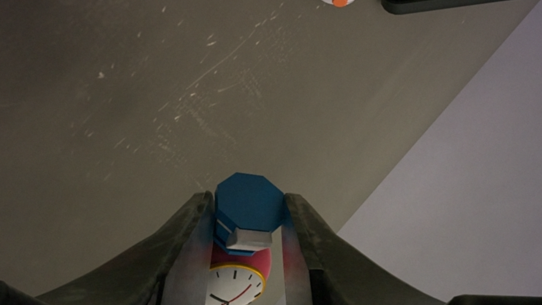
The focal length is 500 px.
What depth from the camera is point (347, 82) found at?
0.37 m

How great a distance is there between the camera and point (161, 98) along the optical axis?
0.24 m

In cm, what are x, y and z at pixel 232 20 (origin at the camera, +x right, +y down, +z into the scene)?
(-1.8, -6.2, 23.8)

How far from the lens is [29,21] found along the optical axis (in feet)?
0.55

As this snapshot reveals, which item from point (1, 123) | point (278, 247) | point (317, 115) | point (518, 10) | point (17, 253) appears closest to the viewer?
point (1, 123)

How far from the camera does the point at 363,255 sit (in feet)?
0.31

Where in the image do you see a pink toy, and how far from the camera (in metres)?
(252,223), 0.135 metres

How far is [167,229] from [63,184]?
13.4 centimetres

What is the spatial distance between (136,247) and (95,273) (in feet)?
0.05

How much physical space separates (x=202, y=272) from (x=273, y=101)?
195 millimetres

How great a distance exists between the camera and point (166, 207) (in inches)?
11.71

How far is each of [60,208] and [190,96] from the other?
0.262ft

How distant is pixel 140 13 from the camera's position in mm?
197

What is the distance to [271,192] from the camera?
14.5 cm

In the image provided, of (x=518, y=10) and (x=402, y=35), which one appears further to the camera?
(x=518, y=10)

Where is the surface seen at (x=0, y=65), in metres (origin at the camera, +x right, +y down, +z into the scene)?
(-0.090, -0.029, 0.168)

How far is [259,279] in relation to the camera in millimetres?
152

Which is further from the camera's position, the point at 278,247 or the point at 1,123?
the point at 278,247
